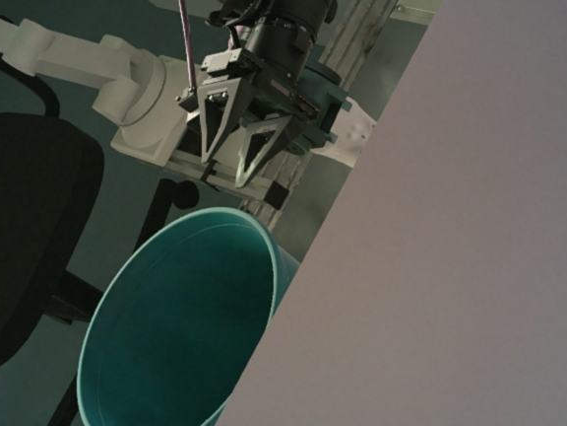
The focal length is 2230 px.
The spot at [92, 334]: less than 5 ft from camera? no
Tell me: the spot at [274, 48] or the spot at [12, 41], which is nearer the camera? the spot at [274, 48]
Range to the spot at [122, 314] in feet? 6.9 ft
Camera distance of the spot at [227, 92] in feet? 6.6 ft
Q: distance between the spot at [329, 126] and the spot at [92, 334] in feet? 1.4 ft
the depth at the spot at [166, 260] in feet? 6.9 ft
